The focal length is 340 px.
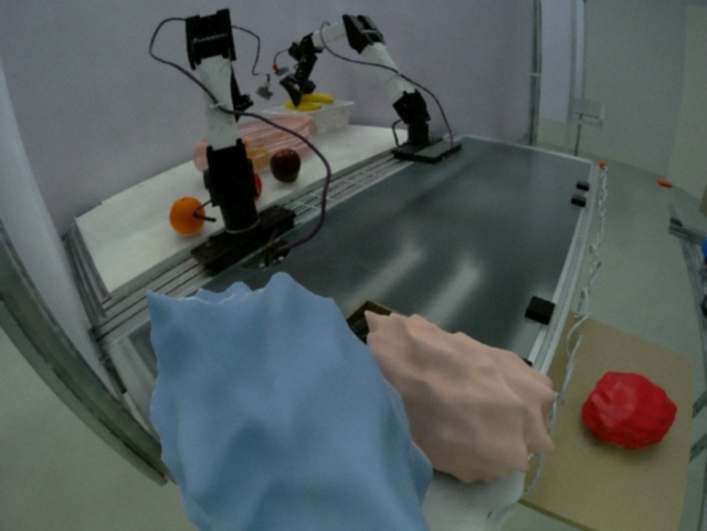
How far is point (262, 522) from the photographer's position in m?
0.100

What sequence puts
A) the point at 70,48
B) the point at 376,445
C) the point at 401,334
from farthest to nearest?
the point at 70,48, the point at 401,334, the point at 376,445

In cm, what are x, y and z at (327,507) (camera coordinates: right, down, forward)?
(-0.9, 8.4, 9.8)

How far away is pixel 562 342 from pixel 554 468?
0.193 meters

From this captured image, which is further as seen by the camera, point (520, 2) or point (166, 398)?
point (520, 2)

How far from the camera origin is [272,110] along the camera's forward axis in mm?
1362

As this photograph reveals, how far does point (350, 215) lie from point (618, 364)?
52.5 centimetres

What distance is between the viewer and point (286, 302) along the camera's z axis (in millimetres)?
145

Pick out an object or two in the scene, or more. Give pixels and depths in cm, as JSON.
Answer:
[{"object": "red bag", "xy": [609, 417], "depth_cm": 26.7}, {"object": "bananas", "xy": [288, 105], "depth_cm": 119.0}, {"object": "blue cloth", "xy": [283, 356], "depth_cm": 12.7}, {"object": "dark red apple", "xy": [284, 165], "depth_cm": 77.0}]

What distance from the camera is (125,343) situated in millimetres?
403

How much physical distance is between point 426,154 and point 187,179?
0.743m

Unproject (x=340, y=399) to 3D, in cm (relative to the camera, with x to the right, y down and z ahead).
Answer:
(-0.4, 4.7, 11.4)

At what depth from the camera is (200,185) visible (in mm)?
918

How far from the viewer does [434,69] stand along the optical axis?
1.071 metres

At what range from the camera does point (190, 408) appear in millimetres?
117

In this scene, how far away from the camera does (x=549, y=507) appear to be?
23.9 centimetres

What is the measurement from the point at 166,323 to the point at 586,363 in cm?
47.6

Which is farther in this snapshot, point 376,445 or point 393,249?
point 393,249
